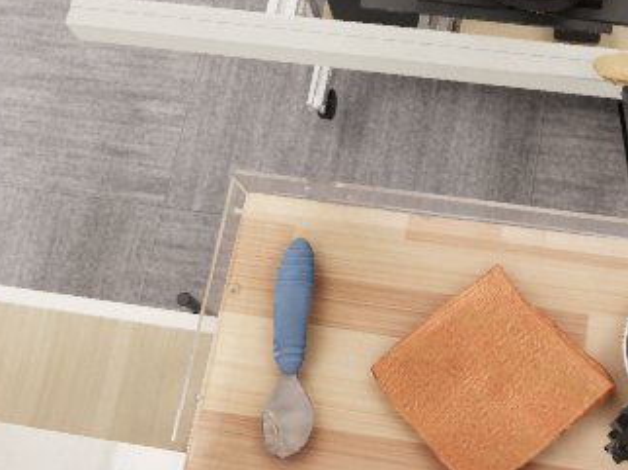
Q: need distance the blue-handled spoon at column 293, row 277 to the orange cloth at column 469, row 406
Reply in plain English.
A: Between the blue-handled spoon at column 293, row 277 and the orange cloth at column 469, row 406, the distance is 12.7 cm.
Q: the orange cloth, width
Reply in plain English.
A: The physical width of the orange cloth comes out to 9.8 cm.
